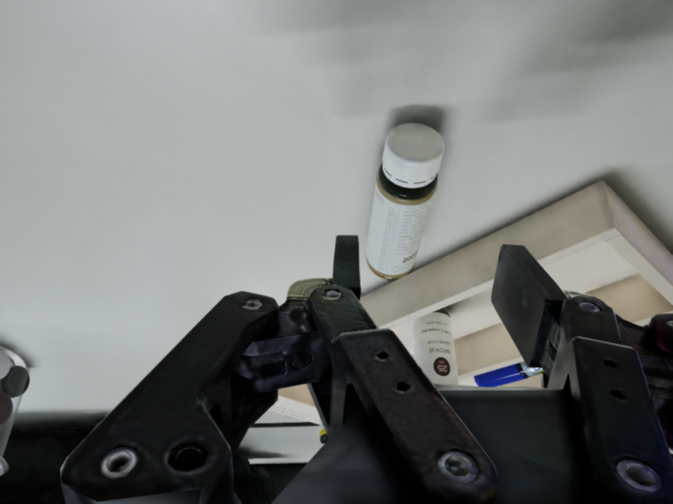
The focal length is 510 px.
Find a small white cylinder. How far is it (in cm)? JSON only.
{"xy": [402, 223], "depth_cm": 20.6}
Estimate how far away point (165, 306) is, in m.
0.32
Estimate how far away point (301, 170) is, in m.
0.22
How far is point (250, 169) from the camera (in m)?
0.22
